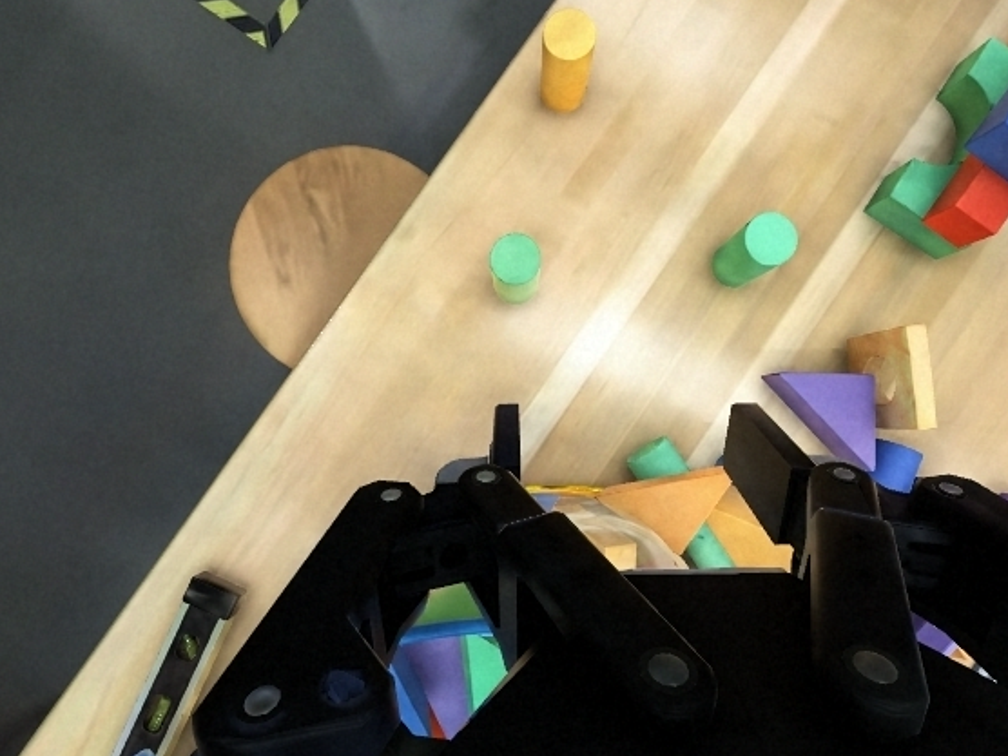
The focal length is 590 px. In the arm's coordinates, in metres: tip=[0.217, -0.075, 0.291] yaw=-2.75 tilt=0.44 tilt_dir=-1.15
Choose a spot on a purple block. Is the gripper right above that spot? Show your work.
Purple block: at (845, 403)
Where the gripper would land: (556, 418)
Offset right in the picture ≈ 0.219 m
Offset up in the picture ≈ 0.010 m
Picture right, in the arm's axes = (cos(yaw), sin(yaw)) = (cos(-2.75), sin(-2.75)) = (-0.924, -0.382)
Picture up, in the arm's axes = (-sin(yaw), cos(yaw)) = (0.382, -0.924)
Move = offset right * picture right + offset up * picture up = 0.219 * (-0.924, -0.382) + 0.010 * (0.382, -0.924) = (-0.199, -0.093) m
Goal = tip + move = (0.217, -0.075) + (-0.199, -0.093) = (0.018, -0.168) m
Length of the move = sqrt((-0.199)^2 + (-0.093)^2) = 0.220 m
Lined up (within 0.02 m)? 0.220 >= 0.02, so no
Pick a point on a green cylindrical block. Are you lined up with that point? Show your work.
Green cylindrical block: at (664, 454)
Where the gripper would land: (556, 418)
Offset right in the picture ≈ 0.080 m
Offset up in the picture ≈ -0.027 m
Picture right, in the arm's axes = (cos(yaw), sin(yaw)) = (cos(-2.75), sin(-2.75)) = (-0.924, -0.382)
Picture up, in the arm's axes = (-sin(yaw), cos(yaw)) = (0.382, -0.924)
Move = offset right * picture right + offset up * picture up = 0.080 * (-0.924, -0.382) + (-0.027) * (0.382, -0.924) = (-0.084, -0.006) m
Goal = tip + move = (0.217, -0.075) + (-0.084, -0.006) = (0.133, -0.081) m
Length of the move = sqrt((-0.084)^2 + (-0.006)^2) = 0.084 m
Lined up (within 0.02 m)? 0.084 >= 0.02, so no
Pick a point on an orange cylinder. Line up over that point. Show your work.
Orange cylinder: at (564, 57)
Where the gripper would land: (556, 418)
Offset right in the picture ≈ 0.005 m
Offset up in the picture ≈ 0.258 m
Picture right, in the arm's axes = (cos(yaw), sin(yaw)) = (cos(-2.75), sin(-2.75)) = (-0.924, -0.382)
Picture up, in the arm's axes = (-sin(yaw), cos(yaw)) = (0.382, -0.924)
Move = offset right * picture right + offset up * picture up = 0.005 * (-0.924, -0.382) + 0.258 * (0.382, -0.924) = (0.094, -0.240) m
Goal = tip + move = (0.217, -0.075) + (0.094, -0.240) = (0.311, -0.315) m
Length of the move = sqrt(0.094^2 + (-0.240)^2) = 0.258 m
Lined up before moving (within 0.02 m)? 0.258 >= 0.02, so no
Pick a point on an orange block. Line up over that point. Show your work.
Orange block: at (900, 339)
Where the gripper would land: (556, 418)
Offset right in the picture ≈ 0.243 m
Offset up in the picture ≈ 0.054 m
Picture right, in the arm's axes = (cos(yaw), sin(yaw)) = (cos(-2.75), sin(-2.75)) = (-0.924, -0.382)
Picture up, in the arm's axes = (-sin(yaw), cos(yaw)) = (0.382, -0.924)
Move = offset right * picture right + offset up * picture up = 0.243 * (-0.924, -0.382) + 0.054 * (0.382, -0.924) = (-0.204, -0.143) m
Goal = tip + move = (0.217, -0.075) + (-0.204, -0.143) = (0.013, -0.218) m
Length of the move = sqrt((-0.204)^2 + (-0.143)^2) = 0.249 m
Lined up before moving (within 0.02 m)? 0.249 >= 0.02, so no
